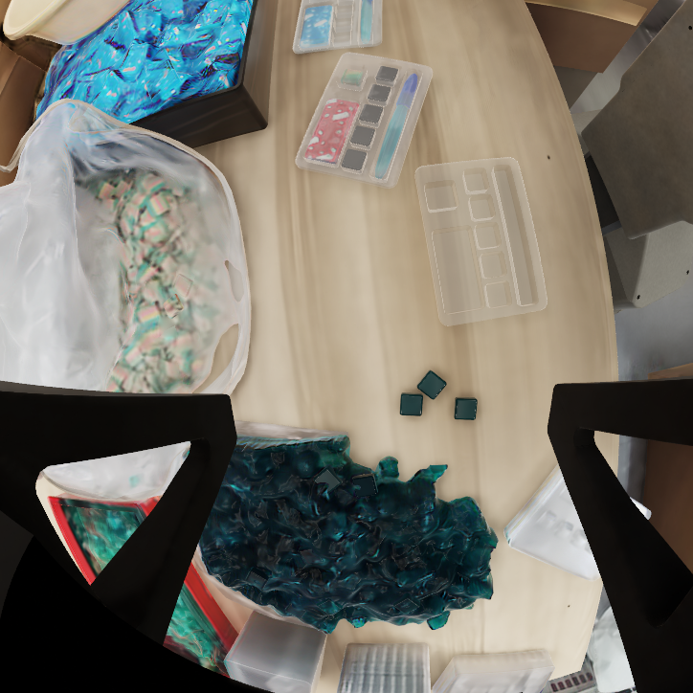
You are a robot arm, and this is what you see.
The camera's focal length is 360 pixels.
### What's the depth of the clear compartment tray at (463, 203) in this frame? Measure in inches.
11.5 inches

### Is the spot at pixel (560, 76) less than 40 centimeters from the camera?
no

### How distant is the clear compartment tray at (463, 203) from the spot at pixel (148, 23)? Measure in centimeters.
40.5 centimeters

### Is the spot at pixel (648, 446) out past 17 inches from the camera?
yes

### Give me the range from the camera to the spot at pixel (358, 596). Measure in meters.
0.319 meters

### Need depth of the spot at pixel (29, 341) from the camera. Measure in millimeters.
218 millimeters

